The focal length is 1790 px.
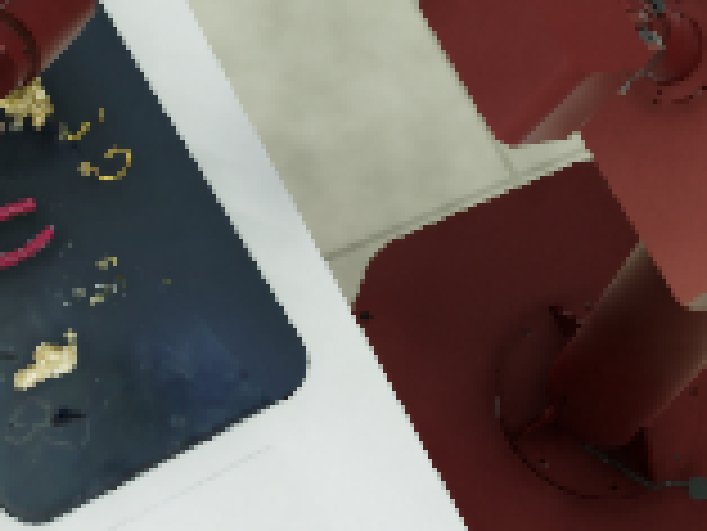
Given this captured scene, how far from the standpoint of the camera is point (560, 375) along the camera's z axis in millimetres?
2043

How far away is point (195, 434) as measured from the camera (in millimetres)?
1485

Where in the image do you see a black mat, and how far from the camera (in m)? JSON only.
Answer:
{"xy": [191, 339], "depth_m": 1.517}

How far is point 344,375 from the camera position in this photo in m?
1.56

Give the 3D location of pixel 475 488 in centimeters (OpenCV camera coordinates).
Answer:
(13.9, 25.6, 205.9)

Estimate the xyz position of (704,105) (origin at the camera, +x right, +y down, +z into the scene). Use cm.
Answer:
(22.0, -10.0, 113.0)

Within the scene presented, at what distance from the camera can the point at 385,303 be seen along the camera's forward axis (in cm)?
213.3

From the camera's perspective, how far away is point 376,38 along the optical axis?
2.54m

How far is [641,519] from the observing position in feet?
6.79

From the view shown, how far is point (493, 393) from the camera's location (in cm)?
210.7

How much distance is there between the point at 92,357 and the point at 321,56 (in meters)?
1.10

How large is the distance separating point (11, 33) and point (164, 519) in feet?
1.46

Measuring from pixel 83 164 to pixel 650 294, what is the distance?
0.56 m

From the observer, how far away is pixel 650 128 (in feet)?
3.76

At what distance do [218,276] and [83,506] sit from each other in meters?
0.23
